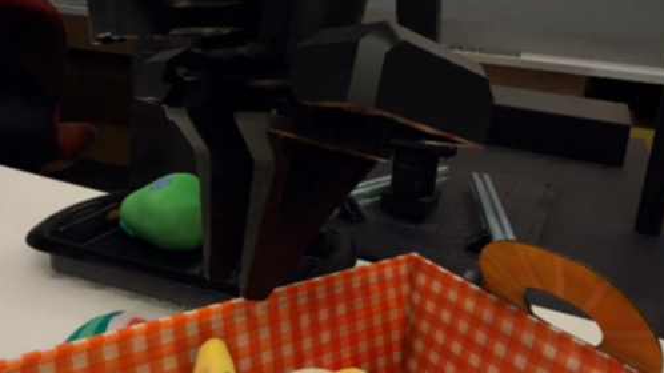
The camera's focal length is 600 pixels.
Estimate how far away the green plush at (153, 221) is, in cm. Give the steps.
Actual size ≈ 5.3 cm
Endpoints: (152, 182), (155, 244)
Size in the image = √((155 - 152)² + (244 - 182)²) = 62 px
Distance from the camera = focal length × actual size / size in the image = 600 × 5.3 / 62 = 51.3 cm
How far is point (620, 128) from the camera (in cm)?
119.6
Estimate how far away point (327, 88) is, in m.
0.18
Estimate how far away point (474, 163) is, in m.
1.13
